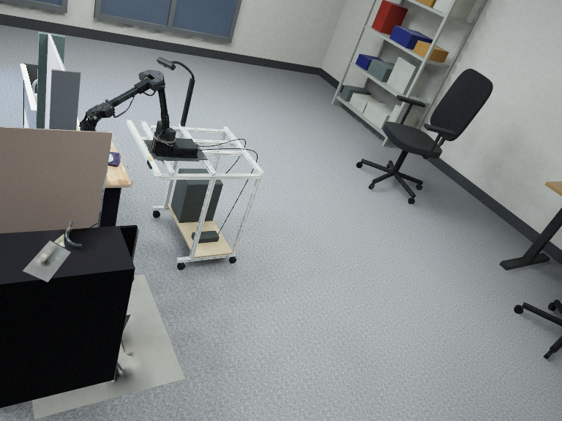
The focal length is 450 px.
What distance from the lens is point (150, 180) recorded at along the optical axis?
9.501ft

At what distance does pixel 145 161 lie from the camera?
10.069 feet

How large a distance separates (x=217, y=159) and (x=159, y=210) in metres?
0.48

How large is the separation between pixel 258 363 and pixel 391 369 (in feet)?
2.28

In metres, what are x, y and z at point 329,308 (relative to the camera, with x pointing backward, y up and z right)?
(-2.447, -0.533, 0.266)

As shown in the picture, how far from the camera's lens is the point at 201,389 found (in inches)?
71.20

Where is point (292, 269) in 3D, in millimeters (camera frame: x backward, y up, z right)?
(-2618, -344, 66)

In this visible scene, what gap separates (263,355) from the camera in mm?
2046

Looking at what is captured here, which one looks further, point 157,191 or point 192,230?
point 157,191

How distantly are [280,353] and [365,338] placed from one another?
514 millimetres

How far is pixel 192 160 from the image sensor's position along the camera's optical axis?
2044 millimetres

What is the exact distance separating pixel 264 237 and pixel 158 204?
0.68 meters

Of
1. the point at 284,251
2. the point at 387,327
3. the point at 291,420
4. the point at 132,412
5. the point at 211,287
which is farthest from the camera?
the point at 284,251

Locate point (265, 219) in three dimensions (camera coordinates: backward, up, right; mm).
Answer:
(-2953, -60, -99)

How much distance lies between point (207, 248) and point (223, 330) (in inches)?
18.83

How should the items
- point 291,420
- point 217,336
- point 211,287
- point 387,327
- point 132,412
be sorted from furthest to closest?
point 387,327
point 211,287
point 217,336
point 291,420
point 132,412

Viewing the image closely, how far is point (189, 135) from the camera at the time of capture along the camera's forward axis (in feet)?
7.38

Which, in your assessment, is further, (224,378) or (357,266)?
(357,266)

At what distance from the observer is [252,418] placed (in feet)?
5.83

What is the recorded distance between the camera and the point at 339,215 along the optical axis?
329.9cm

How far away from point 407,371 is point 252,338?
31.94 inches

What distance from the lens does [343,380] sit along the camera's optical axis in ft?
6.80

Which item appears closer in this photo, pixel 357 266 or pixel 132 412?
pixel 132 412
